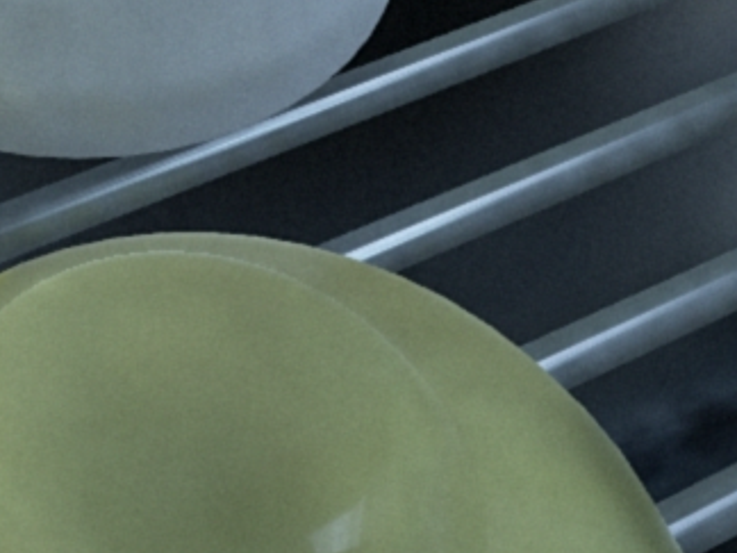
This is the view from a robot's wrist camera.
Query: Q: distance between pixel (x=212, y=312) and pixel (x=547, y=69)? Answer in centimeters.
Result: 14.7
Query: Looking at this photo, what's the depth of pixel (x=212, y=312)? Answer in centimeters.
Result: 8.0
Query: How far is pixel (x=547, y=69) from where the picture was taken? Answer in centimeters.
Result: 21.9
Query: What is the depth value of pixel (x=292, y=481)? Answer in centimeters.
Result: 7.4
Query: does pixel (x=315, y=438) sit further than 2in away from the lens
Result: yes
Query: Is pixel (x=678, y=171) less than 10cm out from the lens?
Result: no
